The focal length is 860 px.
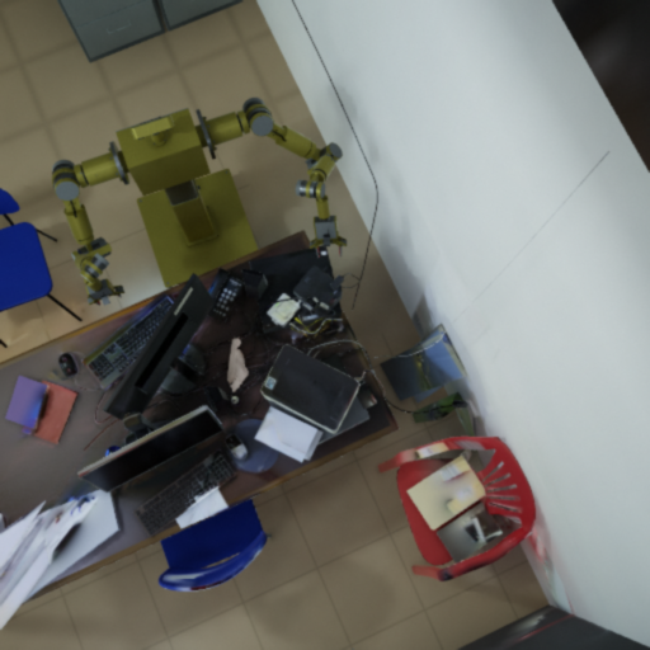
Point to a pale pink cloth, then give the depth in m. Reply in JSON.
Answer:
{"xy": [236, 377], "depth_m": 3.686}

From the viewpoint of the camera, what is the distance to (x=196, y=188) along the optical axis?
3.831 meters

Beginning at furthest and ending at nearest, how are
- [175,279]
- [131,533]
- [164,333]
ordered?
[175,279]
[131,533]
[164,333]

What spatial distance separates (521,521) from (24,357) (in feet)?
7.380

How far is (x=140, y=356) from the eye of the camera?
10.710 ft

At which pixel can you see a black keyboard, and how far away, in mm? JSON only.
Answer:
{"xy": [156, 517], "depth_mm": 3568}

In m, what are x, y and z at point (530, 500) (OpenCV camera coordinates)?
(0.857, 0.735, 3.578)

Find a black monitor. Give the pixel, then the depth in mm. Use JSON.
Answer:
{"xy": [166, 357], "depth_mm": 3427}

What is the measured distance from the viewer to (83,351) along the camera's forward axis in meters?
3.732

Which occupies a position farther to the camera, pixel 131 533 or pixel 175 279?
pixel 175 279

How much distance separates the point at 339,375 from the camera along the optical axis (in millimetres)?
3411

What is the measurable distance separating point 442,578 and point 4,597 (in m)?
1.807

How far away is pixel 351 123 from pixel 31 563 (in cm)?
234.6

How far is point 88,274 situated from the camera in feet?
10.677

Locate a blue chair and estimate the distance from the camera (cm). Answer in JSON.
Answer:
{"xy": [28, 274], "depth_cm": 411.9}

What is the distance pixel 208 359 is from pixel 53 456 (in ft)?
2.519

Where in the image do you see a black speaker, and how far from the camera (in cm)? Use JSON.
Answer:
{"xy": [258, 288], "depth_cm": 355.5}

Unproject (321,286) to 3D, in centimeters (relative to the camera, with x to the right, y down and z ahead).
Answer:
(-1.3, -16.3, 361.0)

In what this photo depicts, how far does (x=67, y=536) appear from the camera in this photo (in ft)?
11.568

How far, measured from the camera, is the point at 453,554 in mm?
3836

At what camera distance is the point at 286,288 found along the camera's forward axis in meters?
3.692

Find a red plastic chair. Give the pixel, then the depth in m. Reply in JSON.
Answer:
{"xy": [450, 507], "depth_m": 3.846}

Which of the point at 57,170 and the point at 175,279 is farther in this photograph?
the point at 175,279
